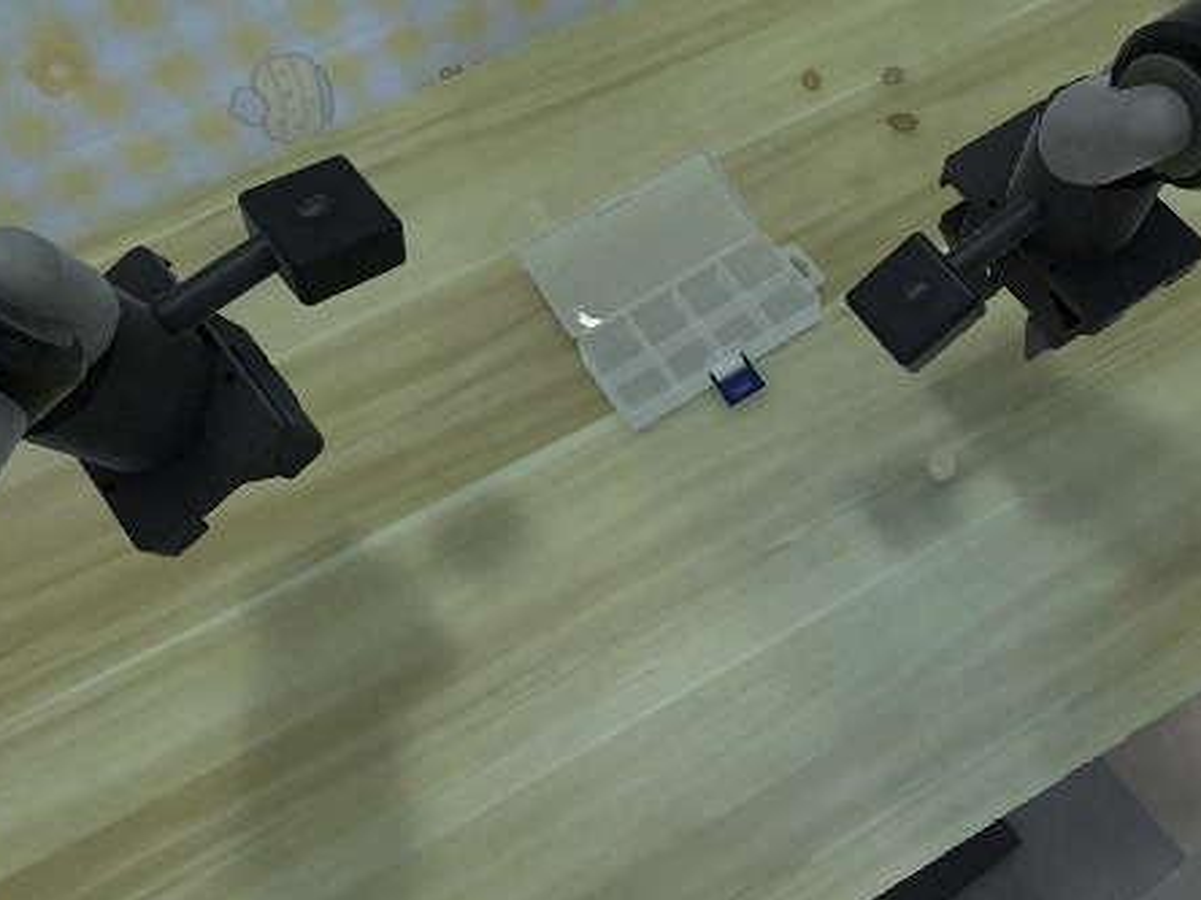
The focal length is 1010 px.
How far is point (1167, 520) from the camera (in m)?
0.569
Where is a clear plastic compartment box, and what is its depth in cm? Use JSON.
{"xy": [647, 263], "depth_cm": 62.3}
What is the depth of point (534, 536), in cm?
57.4
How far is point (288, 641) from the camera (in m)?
0.553
